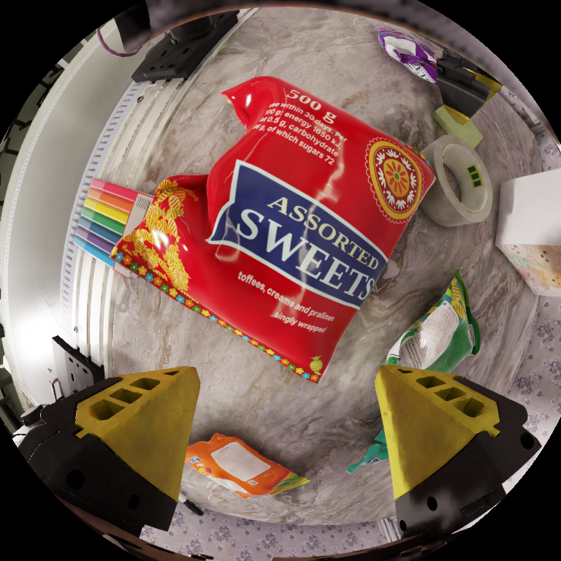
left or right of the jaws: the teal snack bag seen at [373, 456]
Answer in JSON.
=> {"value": "right"}
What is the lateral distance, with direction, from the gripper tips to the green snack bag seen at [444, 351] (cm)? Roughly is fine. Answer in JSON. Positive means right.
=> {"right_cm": 16}
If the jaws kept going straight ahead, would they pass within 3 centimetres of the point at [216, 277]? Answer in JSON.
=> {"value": false}
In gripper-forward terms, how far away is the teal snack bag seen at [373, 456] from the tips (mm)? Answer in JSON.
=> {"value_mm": 28}
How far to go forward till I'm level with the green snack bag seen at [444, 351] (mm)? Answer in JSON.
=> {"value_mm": 63}
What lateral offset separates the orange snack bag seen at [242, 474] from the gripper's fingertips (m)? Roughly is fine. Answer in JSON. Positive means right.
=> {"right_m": -0.05}
